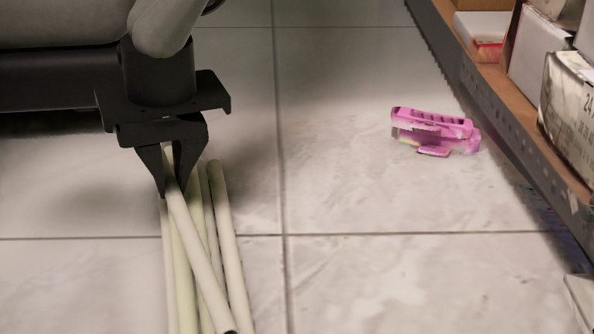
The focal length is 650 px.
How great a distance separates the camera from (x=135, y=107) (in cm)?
51.1

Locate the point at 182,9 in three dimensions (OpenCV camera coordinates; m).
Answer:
(-0.082, -0.113, 0.466)

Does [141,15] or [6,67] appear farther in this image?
[6,67]

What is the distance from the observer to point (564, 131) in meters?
0.58

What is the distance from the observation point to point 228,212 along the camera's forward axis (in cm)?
60.7

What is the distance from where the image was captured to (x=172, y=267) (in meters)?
0.54

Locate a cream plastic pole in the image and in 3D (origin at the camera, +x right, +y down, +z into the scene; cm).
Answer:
(206, 284), at (-6.6, 8.6, 47.9)

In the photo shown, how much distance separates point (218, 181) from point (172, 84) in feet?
0.53

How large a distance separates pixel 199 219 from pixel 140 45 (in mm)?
168

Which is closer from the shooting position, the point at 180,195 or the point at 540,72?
the point at 180,195

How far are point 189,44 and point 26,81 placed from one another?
0.846 ft

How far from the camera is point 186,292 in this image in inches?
19.71

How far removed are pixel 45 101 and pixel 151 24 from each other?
0.27 metres

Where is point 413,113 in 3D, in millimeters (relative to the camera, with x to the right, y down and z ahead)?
(131, -61, 737)

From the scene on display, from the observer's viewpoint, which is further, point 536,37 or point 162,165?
point 536,37

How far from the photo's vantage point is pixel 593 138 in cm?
53.6

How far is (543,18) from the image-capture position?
0.66m

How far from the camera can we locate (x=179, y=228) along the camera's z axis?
1.757 ft
